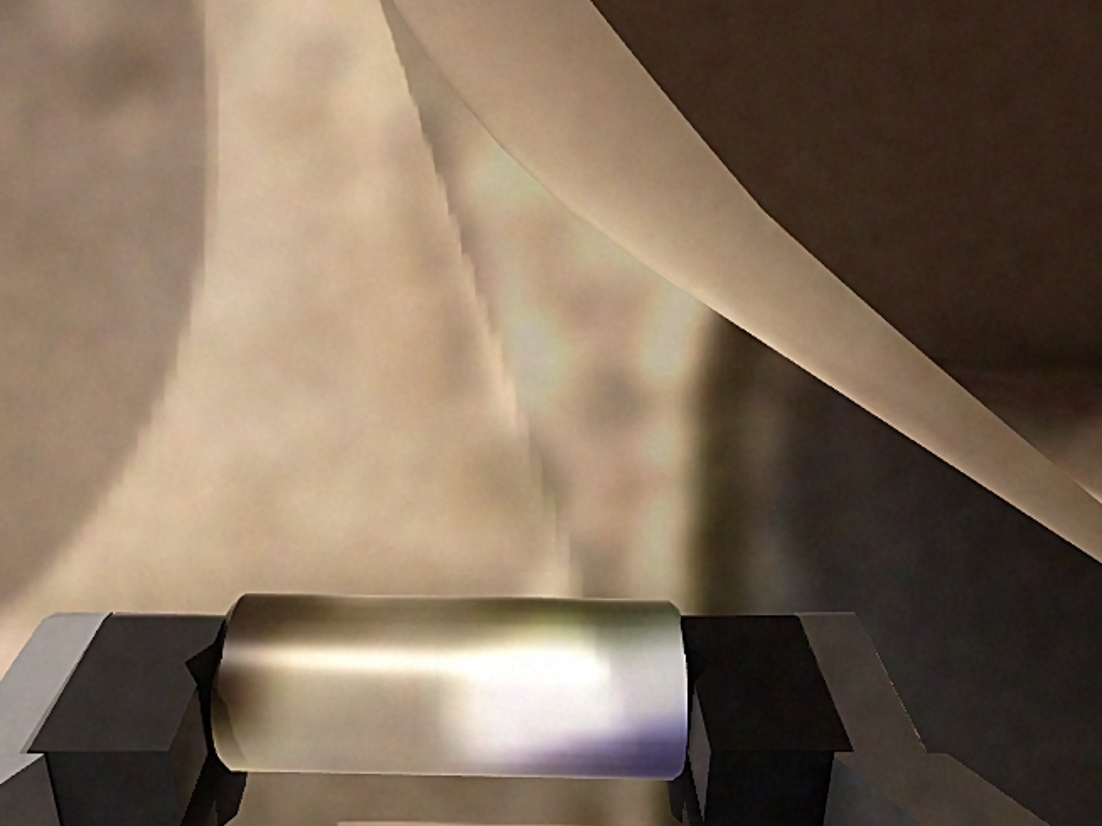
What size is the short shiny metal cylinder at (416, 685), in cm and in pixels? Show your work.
True size ~ 3.6 cm
Edge pixels: (212, 682), (687, 689)
Size in pixels = sqrt((687 - 212)**2 + (689 - 682)**2) = 475 px
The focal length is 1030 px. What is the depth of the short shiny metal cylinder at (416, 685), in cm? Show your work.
Depth = focal length * true size / size in pixels = 1030 * 3.6 / 475 = 7.8 cm
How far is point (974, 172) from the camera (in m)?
0.09
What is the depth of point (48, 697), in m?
0.07
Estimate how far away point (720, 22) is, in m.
0.09
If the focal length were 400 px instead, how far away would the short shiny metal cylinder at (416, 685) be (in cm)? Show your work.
Depth = focal length * true size / size in pixels = 400 * 3.6 / 475 = 3.0 cm
